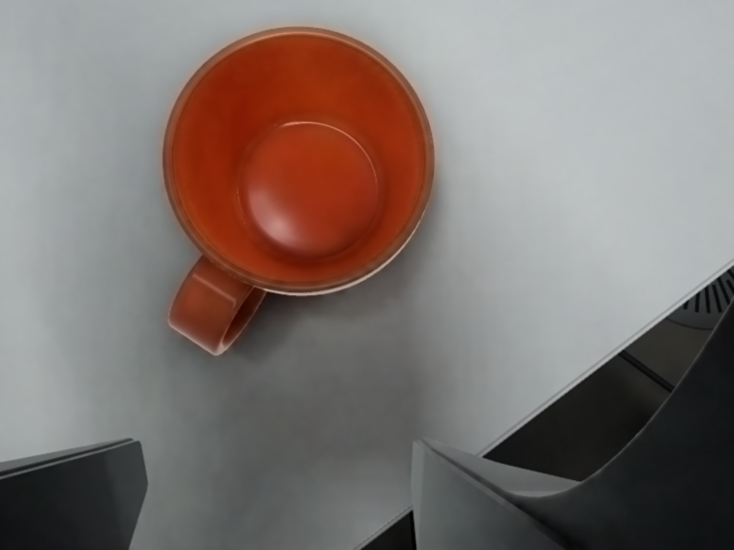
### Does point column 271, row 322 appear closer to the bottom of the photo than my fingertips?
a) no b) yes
a) no

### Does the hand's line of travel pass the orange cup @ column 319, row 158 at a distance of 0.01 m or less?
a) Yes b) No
b) No

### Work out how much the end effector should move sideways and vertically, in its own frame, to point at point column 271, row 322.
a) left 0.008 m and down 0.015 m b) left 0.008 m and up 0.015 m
a) left 0.008 m and down 0.015 m

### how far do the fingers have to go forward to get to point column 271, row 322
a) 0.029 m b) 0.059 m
b) 0.059 m

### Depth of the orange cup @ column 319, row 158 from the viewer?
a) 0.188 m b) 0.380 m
a) 0.188 m

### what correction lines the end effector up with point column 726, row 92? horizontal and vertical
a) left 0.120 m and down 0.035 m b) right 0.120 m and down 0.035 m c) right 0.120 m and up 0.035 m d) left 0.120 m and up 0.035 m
c) right 0.120 m and up 0.035 m

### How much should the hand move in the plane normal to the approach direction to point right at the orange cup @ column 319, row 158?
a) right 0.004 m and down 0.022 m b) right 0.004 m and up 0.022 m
b) right 0.004 m and up 0.022 m

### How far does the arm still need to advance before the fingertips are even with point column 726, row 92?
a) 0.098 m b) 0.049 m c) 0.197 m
a) 0.098 m

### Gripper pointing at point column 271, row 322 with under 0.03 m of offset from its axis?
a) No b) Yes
b) Yes

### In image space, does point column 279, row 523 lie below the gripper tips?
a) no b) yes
b) yes

